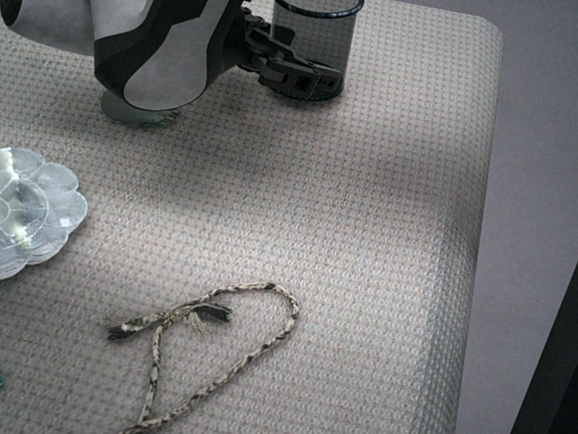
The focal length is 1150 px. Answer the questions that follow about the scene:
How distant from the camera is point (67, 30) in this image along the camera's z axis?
93.7 centimetres

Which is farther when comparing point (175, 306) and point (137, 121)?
point (137, 121)

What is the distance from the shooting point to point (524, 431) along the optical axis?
3.816ft

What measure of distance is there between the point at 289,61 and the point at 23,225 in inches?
11.77

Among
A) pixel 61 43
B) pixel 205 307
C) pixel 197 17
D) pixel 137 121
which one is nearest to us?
pixel 197 17

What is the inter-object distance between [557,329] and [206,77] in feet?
1.478

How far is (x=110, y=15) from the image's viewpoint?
86.2 cm

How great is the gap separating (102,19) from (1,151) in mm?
189

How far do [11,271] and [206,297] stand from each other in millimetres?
153

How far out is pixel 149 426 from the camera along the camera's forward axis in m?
0.797

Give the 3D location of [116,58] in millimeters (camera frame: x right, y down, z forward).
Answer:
(-128, -118, 850)

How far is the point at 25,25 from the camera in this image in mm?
924

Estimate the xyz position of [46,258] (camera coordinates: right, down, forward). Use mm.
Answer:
(-192, 33, 909)

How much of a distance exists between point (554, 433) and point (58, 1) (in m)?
0.572

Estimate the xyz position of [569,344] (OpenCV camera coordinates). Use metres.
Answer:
(0.250, 0.114, 1.033)

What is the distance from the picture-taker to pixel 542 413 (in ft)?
3.558

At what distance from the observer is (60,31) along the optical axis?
3.073ft

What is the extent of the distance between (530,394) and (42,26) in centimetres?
61.2

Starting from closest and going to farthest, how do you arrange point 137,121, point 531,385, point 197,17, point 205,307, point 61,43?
point 197,17, point 205,307, point 61,43, point 137,121, point 531,385

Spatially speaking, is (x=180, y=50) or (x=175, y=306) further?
(x=175, y=306)

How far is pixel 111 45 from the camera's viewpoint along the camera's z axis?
0.853m

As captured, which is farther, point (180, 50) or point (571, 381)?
point (571, 381)

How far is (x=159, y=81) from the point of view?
0.859 meters
